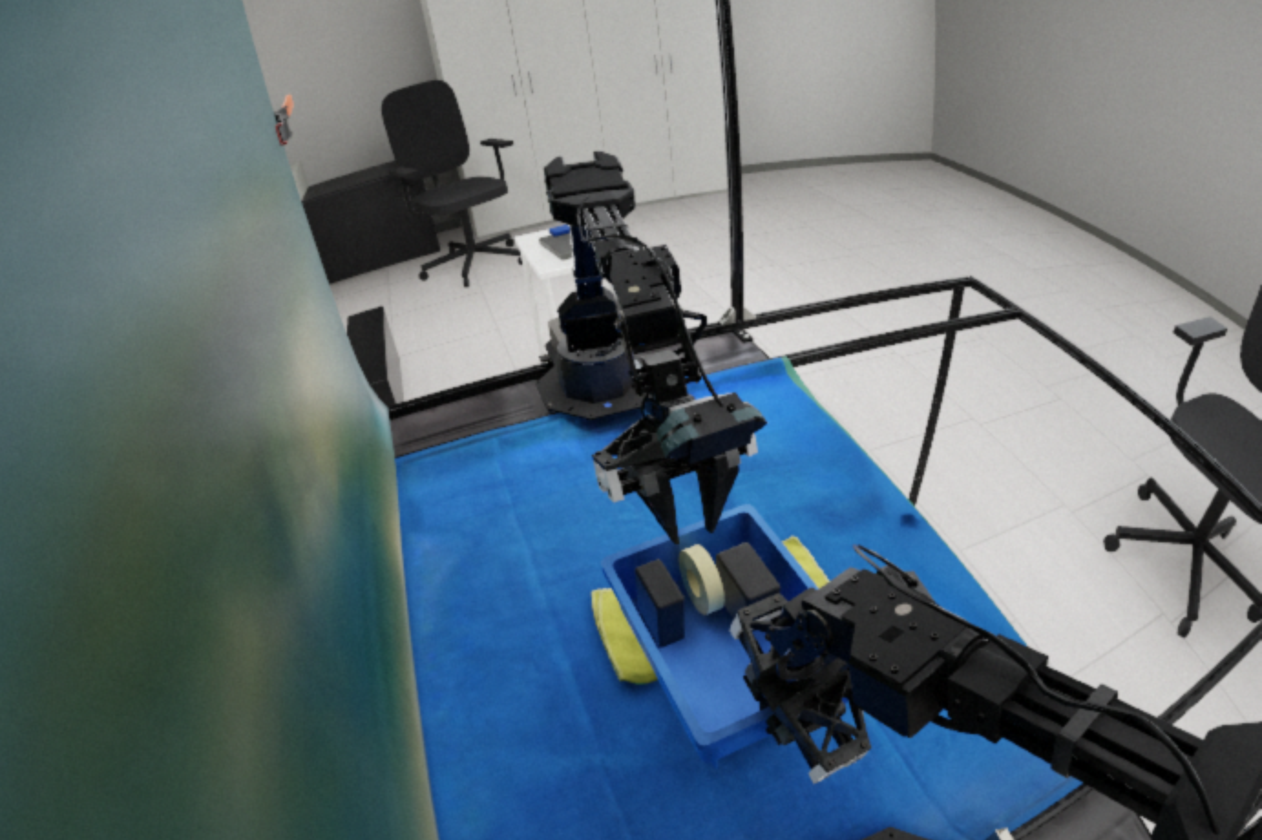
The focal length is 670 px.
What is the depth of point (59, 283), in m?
0.240
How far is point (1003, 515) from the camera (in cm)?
174.2
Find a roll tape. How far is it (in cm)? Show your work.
Position in the image: (704, 587)
Edge pixels: (689, 548), (713, 611)
Apparent size = sqrt((713 - 689)^2 + (611 - 548)^2) = 67 px
Actual size: about 6.9 cm
Distance = focal length * actual size / apparent size = 670 * 6.9 / 67 = 69.0 cm
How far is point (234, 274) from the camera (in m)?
0.531
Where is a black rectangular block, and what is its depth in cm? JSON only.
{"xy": [654, 581], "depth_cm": 64.8}
